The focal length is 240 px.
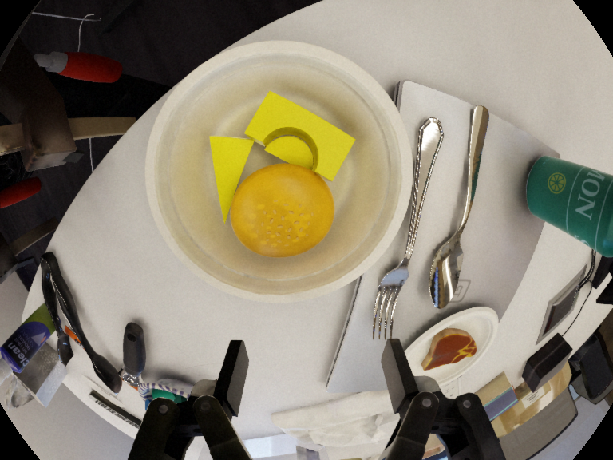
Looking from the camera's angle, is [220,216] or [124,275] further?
[124,275]

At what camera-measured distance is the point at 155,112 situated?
154 mm

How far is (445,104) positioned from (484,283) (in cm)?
18.6

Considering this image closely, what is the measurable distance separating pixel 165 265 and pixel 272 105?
0.582 feet

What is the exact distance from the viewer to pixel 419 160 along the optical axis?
0.523 feet

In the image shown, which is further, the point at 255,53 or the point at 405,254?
the point at 405,254

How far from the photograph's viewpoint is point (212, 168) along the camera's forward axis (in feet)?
0.56

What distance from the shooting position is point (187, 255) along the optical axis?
0.14 m

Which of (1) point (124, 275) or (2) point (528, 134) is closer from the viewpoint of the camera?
(2) point (528, 134)

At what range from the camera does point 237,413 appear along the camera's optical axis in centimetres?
9.1

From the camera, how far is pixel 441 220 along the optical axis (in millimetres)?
180

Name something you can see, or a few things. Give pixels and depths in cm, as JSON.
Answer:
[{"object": "toy bun", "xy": [266, 206], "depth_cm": 14.0}, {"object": "white crumpled packaging", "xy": [348, 437], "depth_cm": 30.0}, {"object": "green soda can", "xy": [555, 193], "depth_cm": 12.6}, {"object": "yellow arch block", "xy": [282, 115], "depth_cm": 13.1}, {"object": "silver fork", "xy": [429, 146], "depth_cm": 15.5}, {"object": "yellow wedge block", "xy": [227, 168], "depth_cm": 14.2}]

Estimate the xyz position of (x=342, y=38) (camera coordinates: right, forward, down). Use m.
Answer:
(0.027, 0.140, -0.143)

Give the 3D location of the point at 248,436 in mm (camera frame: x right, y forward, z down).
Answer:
(-124, 376, 441)

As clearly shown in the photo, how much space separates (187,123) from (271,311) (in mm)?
184

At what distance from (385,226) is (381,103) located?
7.0 centimetres

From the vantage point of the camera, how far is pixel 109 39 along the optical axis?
1.991 feet

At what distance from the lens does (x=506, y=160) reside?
0.16 m
